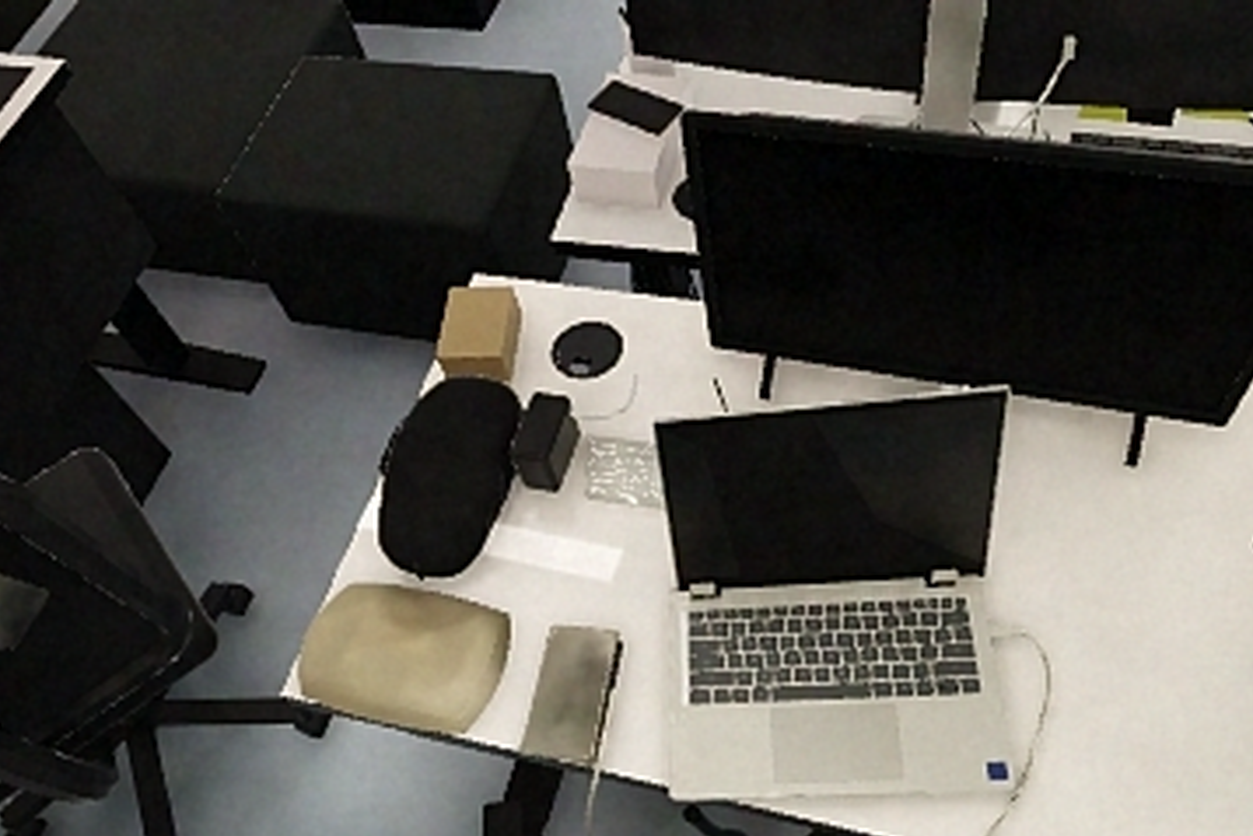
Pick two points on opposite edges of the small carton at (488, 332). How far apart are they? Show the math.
Actual size: about 9.1 cm
Opposite edges: (441, 327), (517, 336)
Size in the image = sqrt((517 - 441)^2 + (336 - 327)^2) = 77 px
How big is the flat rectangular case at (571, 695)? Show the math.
Actual size: about 14.2 cm
Opposite edges: (557, 758), (588, 626)
Size in the image = sqrt((588 - 557)^2 + (758 - 626)^2) = 136 px
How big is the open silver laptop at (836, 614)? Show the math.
Actual size: about 36.7 cm
Opposite edges: (831, 402), (841, 797)
Size in the image = sqrt((841 - 831)^2 + (797 - 402)^2) = 395 px
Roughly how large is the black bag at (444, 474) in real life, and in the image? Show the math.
Actual size: about 23.4 cm
Opposite edges: (404, 569), (486, 378)
Size in the image = sqrt((486 - 404)^2 + (569 - 378)^2) = 208 px
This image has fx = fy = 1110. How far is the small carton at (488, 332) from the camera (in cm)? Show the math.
Distance from the camera = focal length * actual size / size in the image = 1110 * 9.1 / 77 = 131.2 cm
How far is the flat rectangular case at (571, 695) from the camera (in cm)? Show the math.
Distance from the camera = focal length * actual size / size in the image = 1110 * 14.2 / 136 = 115.9 cm
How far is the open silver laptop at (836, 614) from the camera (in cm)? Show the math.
Distance from the camera = focal length * actual size / size in the image = 1110 * 36.7 / 395 = 103.1 cm
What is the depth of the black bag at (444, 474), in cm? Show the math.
Distance from the camera = focal length * actual size / size in the image = 1110 * 23.4 / 208 = 124.9 cm
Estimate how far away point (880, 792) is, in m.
1.026
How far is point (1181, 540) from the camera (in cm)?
112.6
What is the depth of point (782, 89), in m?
1.530
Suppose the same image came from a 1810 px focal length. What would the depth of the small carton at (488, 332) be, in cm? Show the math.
Distance from the camera = focal length * actual size / size in the image = 1810 * 9.1 / 77 = 213.9 cm
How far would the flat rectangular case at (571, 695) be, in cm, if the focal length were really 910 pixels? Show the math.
Distance from the camera = focal length * actual size / size in the image = 910 * 14.2 / 136 = 95.0 cm
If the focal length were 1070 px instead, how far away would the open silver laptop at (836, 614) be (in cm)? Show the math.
Distance from the camera = focal length * actual size / size in the image = 1070 * 36.7 / 395 = 99.4 cm
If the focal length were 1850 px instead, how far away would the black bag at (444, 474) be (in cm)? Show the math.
Distance from the camera = focal length * actual size / size in the image = 1850 * 23.4 / 208 = 208.1 cm
